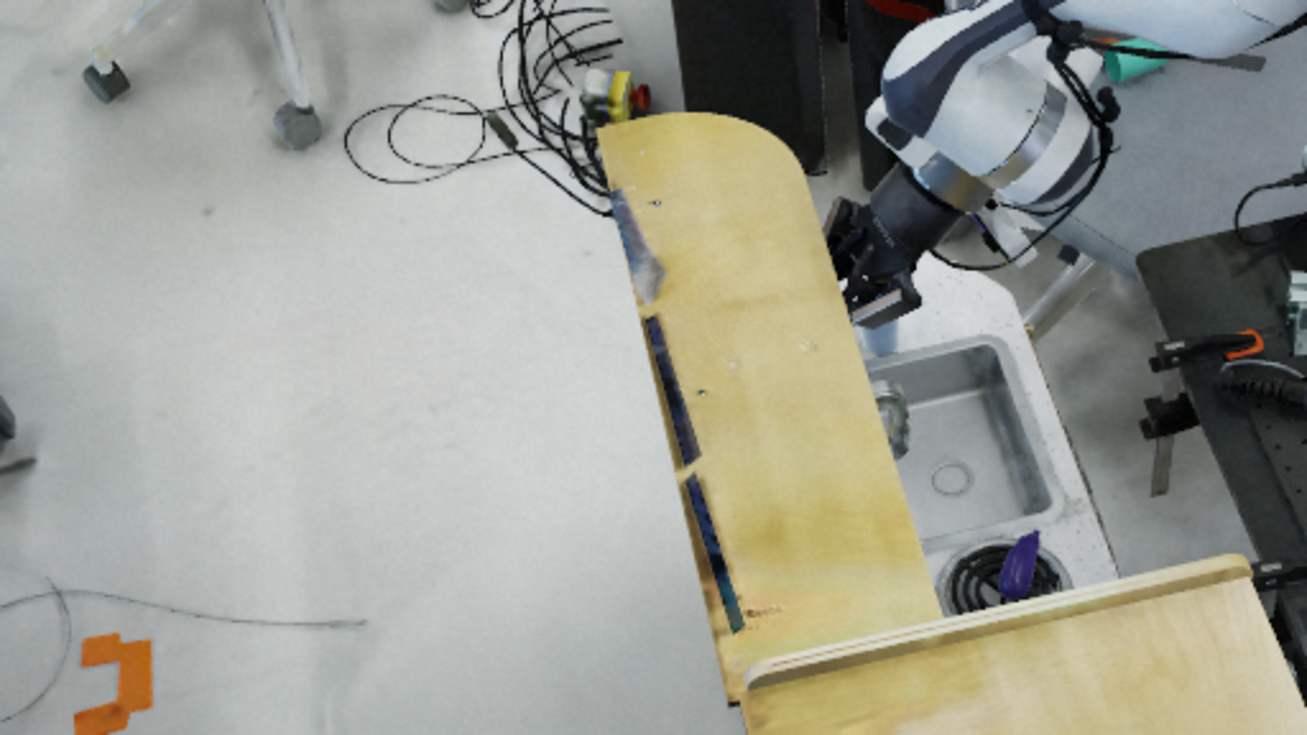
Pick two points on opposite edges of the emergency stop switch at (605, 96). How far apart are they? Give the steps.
Real size ≈ 11.1 cm
Edge pixels: (580, 96), (650, 96)
Size in the image = 650 − 580 = 70 px
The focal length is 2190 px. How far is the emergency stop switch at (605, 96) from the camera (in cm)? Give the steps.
Distance from the camera = focal length × real size ÷ size in the image = 2190 × 11.1 ÷ 70 = 347.3 cm
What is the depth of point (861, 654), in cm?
161.3
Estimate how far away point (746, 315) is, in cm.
187.2
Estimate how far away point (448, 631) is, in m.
2.888
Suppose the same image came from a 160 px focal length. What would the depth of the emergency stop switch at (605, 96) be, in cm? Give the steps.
Distance from the camera = focal length × real size ÷ size in the image = 160 × 11.1 ÷ 70 = 25.4 cm
